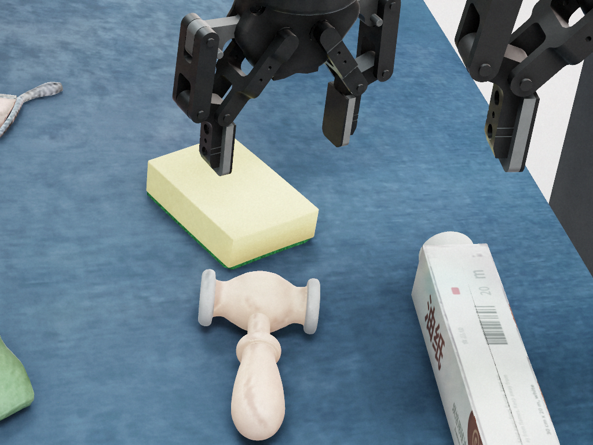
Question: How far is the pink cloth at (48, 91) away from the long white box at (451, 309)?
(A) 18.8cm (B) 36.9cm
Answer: (B) 36.9cm

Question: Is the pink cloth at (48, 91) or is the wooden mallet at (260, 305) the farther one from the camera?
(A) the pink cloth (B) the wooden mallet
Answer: (A) the pink cloth

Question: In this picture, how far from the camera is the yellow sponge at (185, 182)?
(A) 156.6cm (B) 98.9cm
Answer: (B) 98.9cm

